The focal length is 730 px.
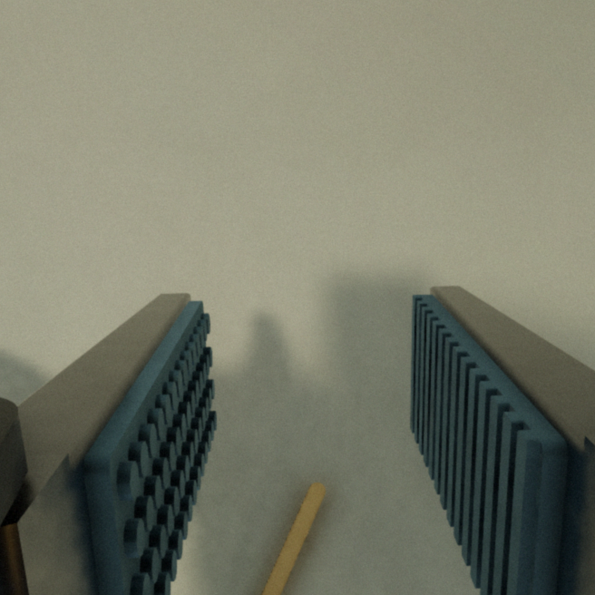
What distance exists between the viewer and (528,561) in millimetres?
57

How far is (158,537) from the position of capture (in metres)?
0.07

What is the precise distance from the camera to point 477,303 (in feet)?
0.33

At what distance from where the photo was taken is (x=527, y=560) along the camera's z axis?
0.06 metres

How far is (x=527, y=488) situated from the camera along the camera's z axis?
5.6 cm

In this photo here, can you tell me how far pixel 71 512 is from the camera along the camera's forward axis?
51 millimetres

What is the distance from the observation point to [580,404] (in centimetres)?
6.0

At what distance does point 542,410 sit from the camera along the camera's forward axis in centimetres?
6.1
